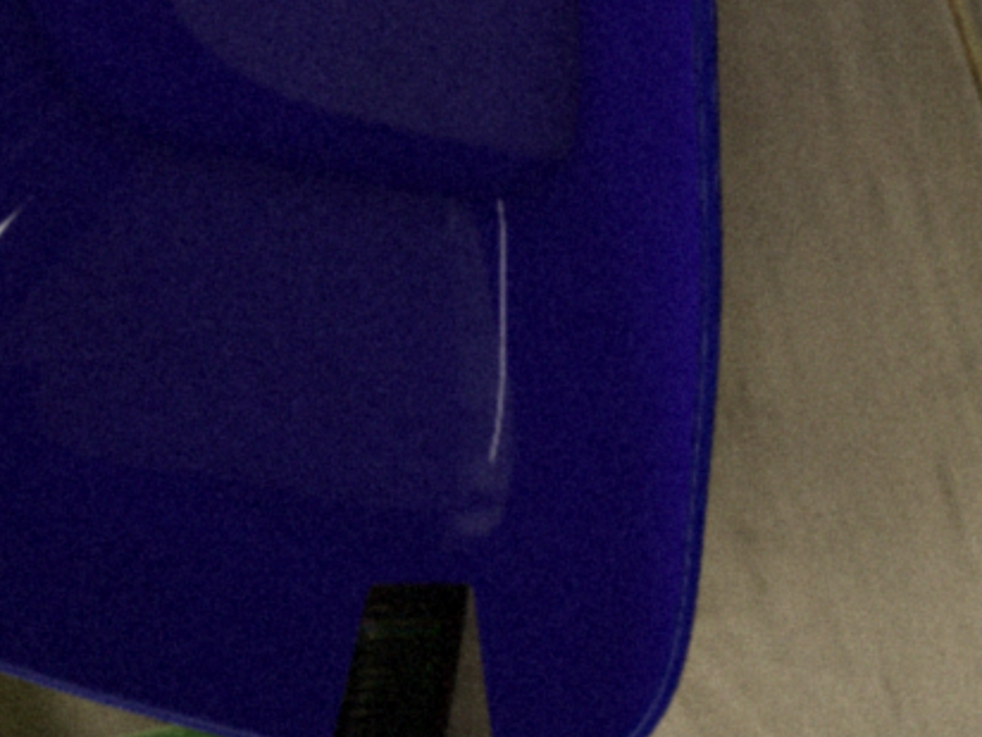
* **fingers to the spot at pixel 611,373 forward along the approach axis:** 3.9 inches
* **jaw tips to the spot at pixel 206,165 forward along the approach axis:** 6.0 inches
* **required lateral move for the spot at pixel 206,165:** Left
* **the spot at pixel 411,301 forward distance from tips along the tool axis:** 5.0 inches
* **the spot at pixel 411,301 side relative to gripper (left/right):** Left
